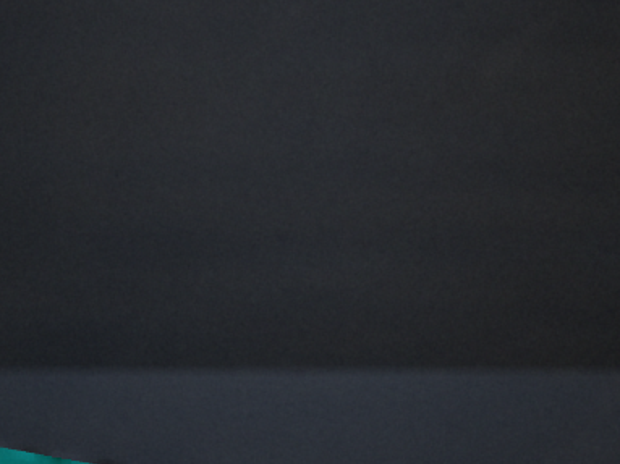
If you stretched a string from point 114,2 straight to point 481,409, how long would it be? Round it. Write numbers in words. One centimetre
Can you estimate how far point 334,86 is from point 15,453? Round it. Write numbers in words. One centimetre
